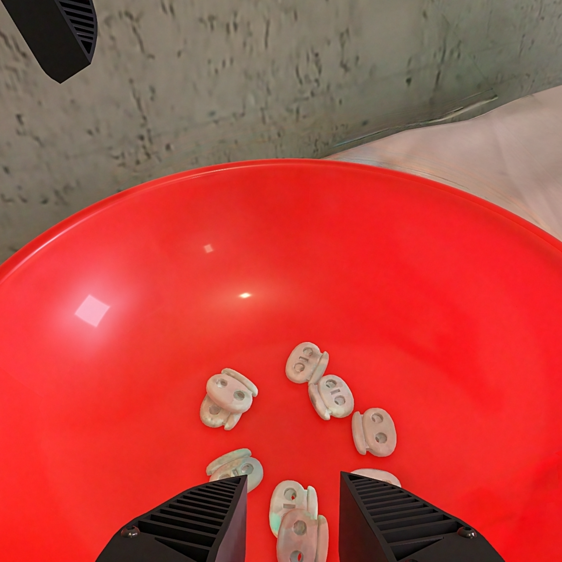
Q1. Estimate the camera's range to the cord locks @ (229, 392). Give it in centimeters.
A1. 23.7 cm

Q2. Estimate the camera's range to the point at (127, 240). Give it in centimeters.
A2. 25.9 cm

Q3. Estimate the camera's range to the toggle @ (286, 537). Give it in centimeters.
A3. 19.2 cm

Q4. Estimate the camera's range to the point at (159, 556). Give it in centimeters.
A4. 10.0 cm

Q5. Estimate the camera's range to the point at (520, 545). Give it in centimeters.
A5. 18.2 cm

